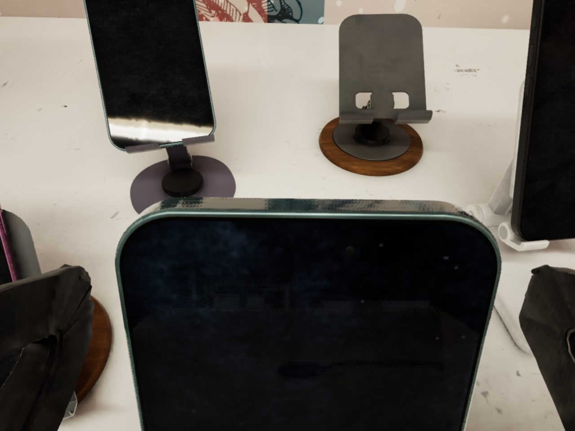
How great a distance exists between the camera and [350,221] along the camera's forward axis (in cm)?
7.3

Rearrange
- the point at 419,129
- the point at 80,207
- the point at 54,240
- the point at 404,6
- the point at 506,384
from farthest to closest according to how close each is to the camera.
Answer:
the point at 404,6
the point at 419,129
the point at 80,207
the point at 54,240
the point at 506,384

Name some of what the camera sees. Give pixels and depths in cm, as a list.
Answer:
- round phone stand [383,139]: 37.0 cm

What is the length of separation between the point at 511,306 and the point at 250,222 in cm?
23.7

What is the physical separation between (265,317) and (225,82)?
43.8 cm

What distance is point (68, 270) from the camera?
76 millimetres

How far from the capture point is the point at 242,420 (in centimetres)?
9.0

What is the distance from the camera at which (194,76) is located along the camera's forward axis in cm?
28.6

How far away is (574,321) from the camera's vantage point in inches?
2.91

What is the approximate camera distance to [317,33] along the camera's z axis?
58.5 cm

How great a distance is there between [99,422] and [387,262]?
20.3 centimetres

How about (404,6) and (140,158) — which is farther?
(404,6)

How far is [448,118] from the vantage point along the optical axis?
1.396 feet

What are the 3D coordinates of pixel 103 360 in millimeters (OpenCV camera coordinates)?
(-102, 80, 231)

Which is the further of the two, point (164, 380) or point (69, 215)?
point (69, 215)

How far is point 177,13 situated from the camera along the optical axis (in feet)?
0.93

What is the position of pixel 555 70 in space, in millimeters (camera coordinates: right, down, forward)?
(136, -74, 213)

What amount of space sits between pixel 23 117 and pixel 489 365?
0.46 m
